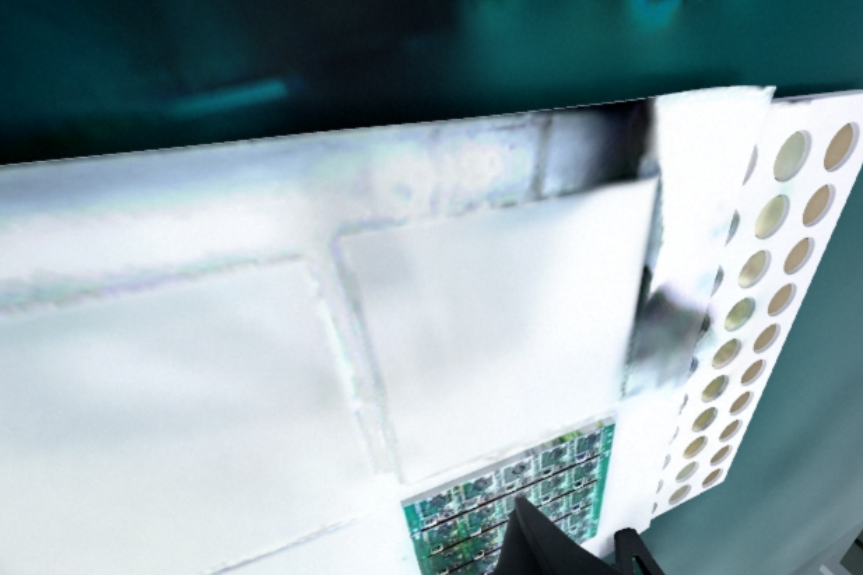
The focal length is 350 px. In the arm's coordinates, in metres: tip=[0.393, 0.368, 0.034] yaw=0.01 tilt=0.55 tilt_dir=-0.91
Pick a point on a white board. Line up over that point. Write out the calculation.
White board: at (772, 211)
Where the gripper would land: (457, 385)
Gap right in the image ≈ 0.164 m
Gap up in the image ≈ 0.053 m
Image right, in the arm's axes = (cos(yaw), sin(yaw)) = (cos(0.01), sin(0.01)) = (1.000, 0.010)
Image up, in the arm's axes = (-sin(yaw), cos(yaw)) = (-0.010, 1.000)
Move = gap right × image right + gap up × image up = 0.164 × (1.000, 0.010) + 0.053 × (-0.010, 1.000) = (0.163, 0.055) m
New position = tip + move = (0.393, 0.368) + (0.163, 0.055) = (0.556, 0.423) m
Length of the move = √(0.163² + 0.055²) = 0.172 m
Lined up already (within 0.02 m)? 0.172 ≥ 0.02, so no
